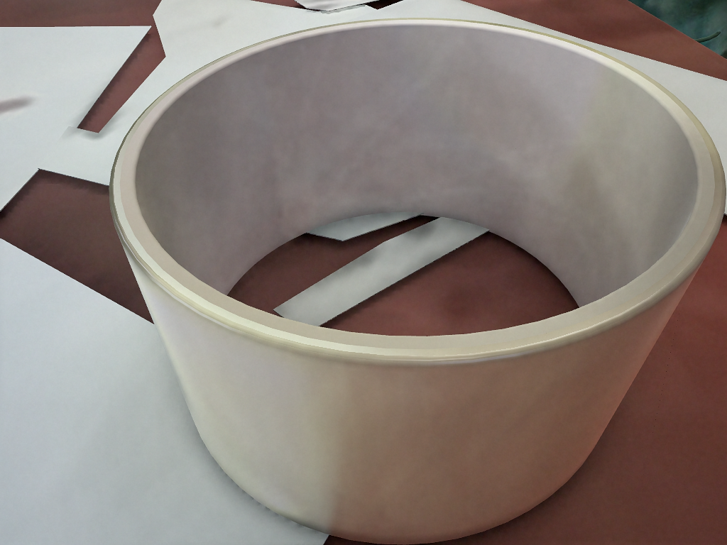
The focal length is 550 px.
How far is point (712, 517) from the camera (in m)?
0.091
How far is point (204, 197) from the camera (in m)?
0.108
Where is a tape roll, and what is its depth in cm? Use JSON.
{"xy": [340, 124], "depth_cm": 12.4}
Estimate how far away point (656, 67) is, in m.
0.194
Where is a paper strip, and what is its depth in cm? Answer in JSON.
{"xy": [417, 242], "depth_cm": 13.7}
